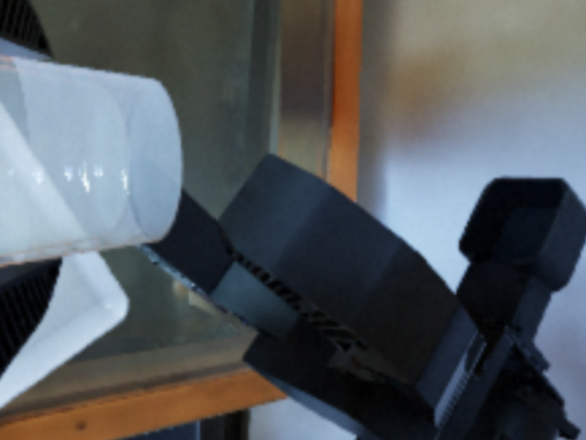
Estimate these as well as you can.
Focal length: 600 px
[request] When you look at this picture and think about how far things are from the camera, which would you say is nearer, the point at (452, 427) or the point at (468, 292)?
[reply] The point at (452, 427) is in front.
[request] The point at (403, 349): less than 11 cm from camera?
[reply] No
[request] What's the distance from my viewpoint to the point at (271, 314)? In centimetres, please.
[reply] 24.5 cm.
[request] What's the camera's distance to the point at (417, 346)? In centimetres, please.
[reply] 15.3 cm from the camera.
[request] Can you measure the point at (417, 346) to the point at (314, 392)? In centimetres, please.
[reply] Close to 6.5 cm.
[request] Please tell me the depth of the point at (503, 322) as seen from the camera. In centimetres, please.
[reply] Roughly 26.2 cm from the viewpoint.
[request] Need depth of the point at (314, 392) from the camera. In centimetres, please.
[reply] 20.7 cm.
